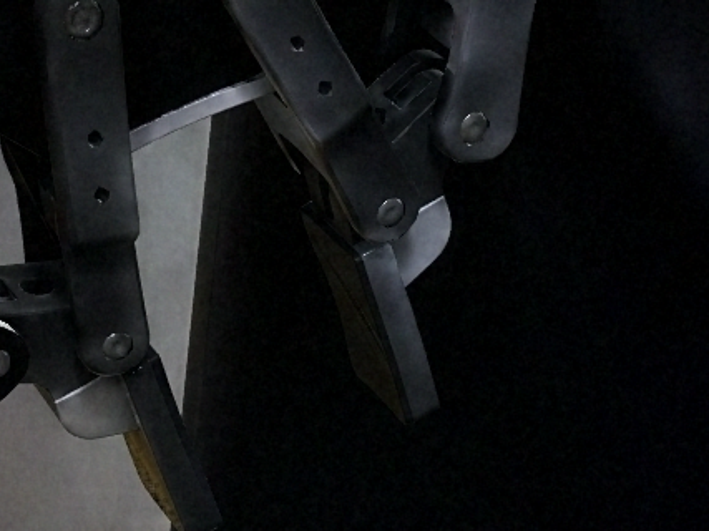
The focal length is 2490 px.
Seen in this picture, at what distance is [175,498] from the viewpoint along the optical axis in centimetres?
40.4

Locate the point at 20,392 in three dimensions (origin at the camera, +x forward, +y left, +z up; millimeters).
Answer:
(701, 94, -36)

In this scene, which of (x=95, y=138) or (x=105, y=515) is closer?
(x=95, y=138)

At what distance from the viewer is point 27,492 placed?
695mm

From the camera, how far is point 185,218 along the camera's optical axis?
1.851 feet

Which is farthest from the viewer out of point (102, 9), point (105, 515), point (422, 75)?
point (105, 515)

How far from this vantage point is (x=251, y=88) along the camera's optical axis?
374 mm

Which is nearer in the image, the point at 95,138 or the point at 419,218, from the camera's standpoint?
the point at 95,138

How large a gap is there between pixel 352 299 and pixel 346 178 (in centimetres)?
3.3

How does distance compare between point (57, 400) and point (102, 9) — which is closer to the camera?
point (102, 9)

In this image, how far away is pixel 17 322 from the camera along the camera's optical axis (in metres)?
0.378

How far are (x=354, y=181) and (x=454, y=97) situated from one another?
21mm

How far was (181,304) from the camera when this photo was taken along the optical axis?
22.31 inches

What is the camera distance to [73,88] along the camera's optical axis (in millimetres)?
353

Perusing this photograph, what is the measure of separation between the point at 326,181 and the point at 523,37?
0.041 m

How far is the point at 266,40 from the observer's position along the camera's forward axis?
36.4 centimetres

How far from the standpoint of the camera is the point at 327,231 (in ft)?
1.332

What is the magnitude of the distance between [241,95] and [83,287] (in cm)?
3.7

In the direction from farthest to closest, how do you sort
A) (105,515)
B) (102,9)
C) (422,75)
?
1. (105,515)
2. (422,75)
3. (102,9)

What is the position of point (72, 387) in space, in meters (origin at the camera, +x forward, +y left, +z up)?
(0.388, 0.044, -0.019)

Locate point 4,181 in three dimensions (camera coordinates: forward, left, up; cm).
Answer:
(71.9, 10.1, 2.4)

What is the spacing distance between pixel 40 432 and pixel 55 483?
0.020 metres
